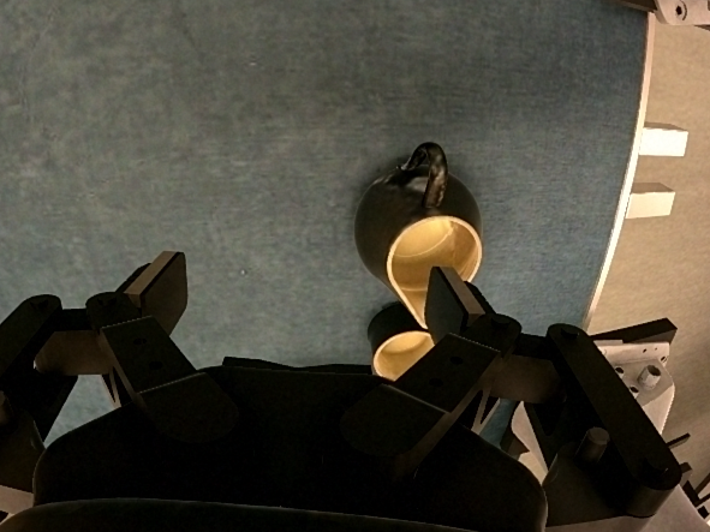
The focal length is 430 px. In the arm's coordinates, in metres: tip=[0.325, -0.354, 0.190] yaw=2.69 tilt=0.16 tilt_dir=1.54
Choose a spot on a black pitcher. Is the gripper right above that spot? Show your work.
Black pitcher: pixel (435, 227)
Where the gripper would land: (302, 153)
Gap right in the picture ~ 0.103 m
Gap up in the picture ~ -0.051 m
Picture right, in the arm's axes = (cos(yaw), sin(yaw)) = (cos(2.69), sin(2.69)) = (-0.900, 0.436)
Picture up, in the arm's axes = (-sin(yaw), cos(yaw)) = (-0.436, -0.900)
Move = gap right * picture right + gap up * picture up = 0.103 * (-0.900, 0.436) + (-0.051) * (-0.436, -0.900) = (-0.070, 0.091) m
Target = tip + move = (0.325, -0.354) + (-0.070, 0.091) = (0.255, -0.263) m
Length of the move = sqrt((-0.070)**2 + 0.091**2) = 0.115 m
Lined up (within 0.02 m)? 0.115 >= 0.02, so no
